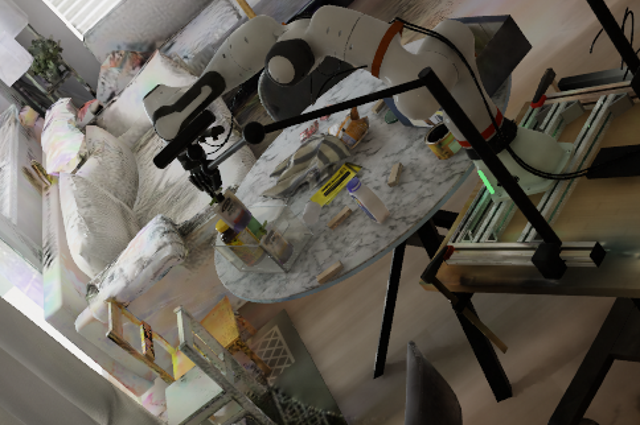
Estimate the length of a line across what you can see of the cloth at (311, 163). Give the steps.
Physical size ≈ 28.4 cm
Opposite edges: (273, 199), (339, 139)
Size in pixels = √((339 - 273)² + (199 - 139)²) = 89 px
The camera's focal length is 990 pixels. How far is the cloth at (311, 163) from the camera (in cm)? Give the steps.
Depth = focal length · physical size / size in pixels = 990 · 28.4 / 89 = 315.9 cm
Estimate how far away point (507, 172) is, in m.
1.969
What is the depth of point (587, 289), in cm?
201.0
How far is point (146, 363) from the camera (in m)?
3.793
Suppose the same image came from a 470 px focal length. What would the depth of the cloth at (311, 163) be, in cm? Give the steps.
Depth = focal length · physical size / size in pixels = 470 · 28.4 / 89 = 150.0 cm
